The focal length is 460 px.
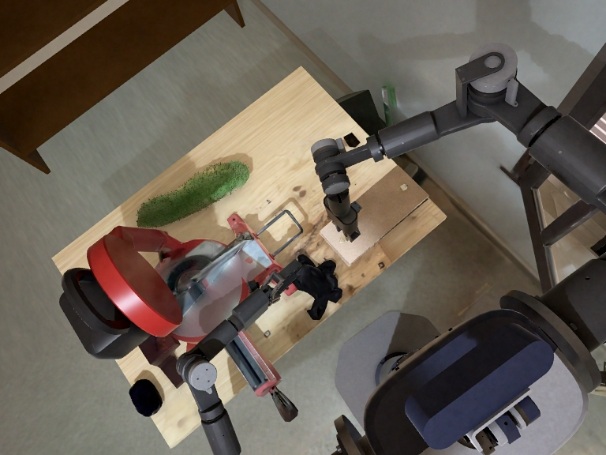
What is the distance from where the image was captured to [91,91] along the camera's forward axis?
230.6 cm

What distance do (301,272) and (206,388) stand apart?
438mm

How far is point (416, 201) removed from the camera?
4.221 ft

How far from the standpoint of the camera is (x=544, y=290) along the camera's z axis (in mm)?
1433

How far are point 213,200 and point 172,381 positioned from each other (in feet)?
1.714

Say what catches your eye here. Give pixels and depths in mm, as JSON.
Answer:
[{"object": "red mitre saw", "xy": [209, 292], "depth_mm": 1234}, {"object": "black cloth", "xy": [319, 283], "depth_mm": 1255}]

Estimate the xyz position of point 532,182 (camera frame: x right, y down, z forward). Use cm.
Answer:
(72.2, -14.3, 144.5)

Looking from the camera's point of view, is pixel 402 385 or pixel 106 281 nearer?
pixel 402 385

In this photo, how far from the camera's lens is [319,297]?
1261 mm

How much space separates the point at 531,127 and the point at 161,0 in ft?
7.436

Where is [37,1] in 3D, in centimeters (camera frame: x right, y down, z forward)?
(-113.4, -96.5, 195.8)

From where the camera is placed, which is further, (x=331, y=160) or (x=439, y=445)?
(x=331, y=160)

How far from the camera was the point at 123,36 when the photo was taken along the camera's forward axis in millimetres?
2379

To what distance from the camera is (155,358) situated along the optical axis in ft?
3.946

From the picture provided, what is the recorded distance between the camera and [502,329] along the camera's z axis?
483 mm

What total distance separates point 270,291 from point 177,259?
0.346 m

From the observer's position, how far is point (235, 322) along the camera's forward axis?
1045 mm

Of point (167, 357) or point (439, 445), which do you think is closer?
point (439, 445)
